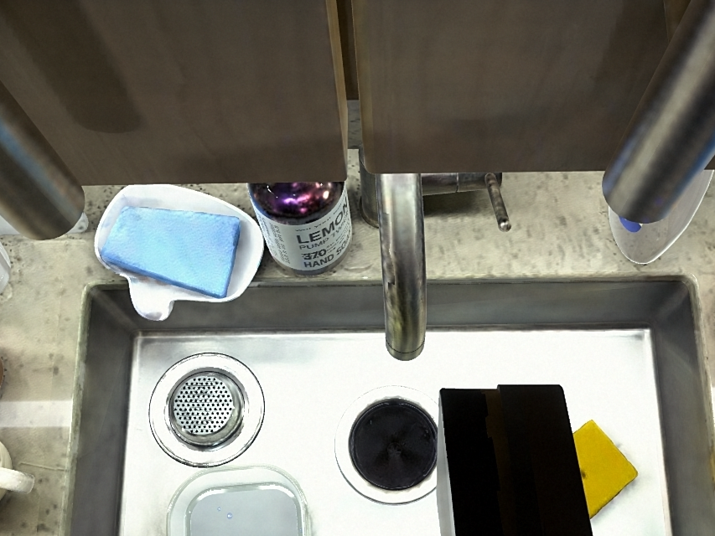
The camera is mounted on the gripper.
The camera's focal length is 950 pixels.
distance from camera to the blue sponge at (148, 232):
79.9 centimeters.
the spot at (500, 404) distance to camera:
10.5 centimeters.
range to the sink strainer at (212, 422):
91.5 centimeters.
the spot at (20, 77) distance from viewpoint:
16.1 centimeters.
the spot at (708, 124) range from camera:
11.2 centimeters.
